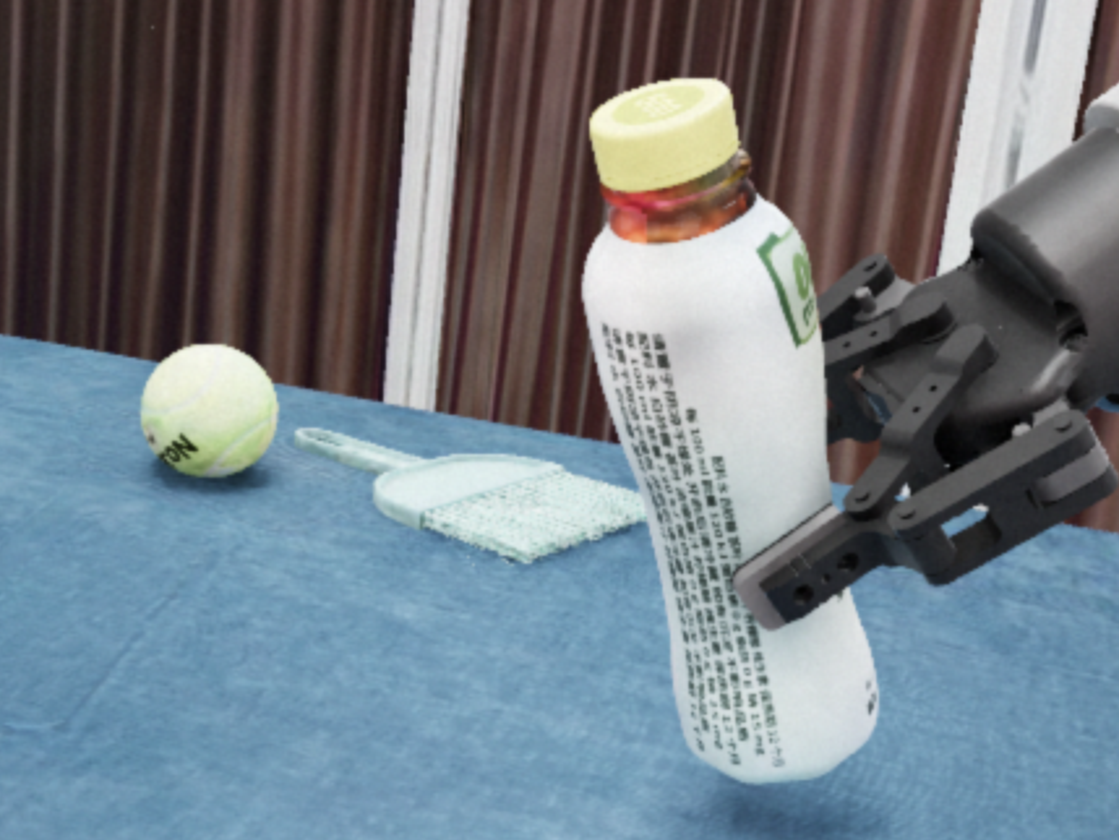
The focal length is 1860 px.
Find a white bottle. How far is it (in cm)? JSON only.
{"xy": [757, 710], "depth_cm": 56.4}
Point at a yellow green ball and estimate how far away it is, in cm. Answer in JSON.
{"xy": [228, 392], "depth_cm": 88.7}
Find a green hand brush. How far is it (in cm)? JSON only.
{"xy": [546, 520], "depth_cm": 87.8}
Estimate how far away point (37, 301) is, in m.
1.249
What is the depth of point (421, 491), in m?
0.909
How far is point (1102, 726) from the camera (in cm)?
71.2
